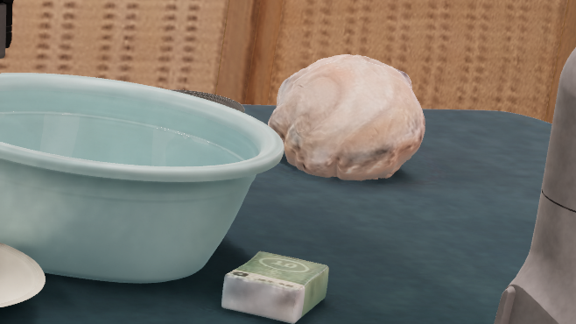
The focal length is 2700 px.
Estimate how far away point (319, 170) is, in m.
2.210
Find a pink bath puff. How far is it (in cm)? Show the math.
Location: (340, 130)
Endpoints: (276, 107), (424, 127)
Apparent size = √((424 - 276)² + (127 - 107)²) = 149 px
Physical size ≈ 12.3 cm
Depth = focal length · physical size / apparent size = 2700 · 12.3 / 149 = 222.9 cm
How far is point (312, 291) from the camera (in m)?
1.839
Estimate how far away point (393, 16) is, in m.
2.858
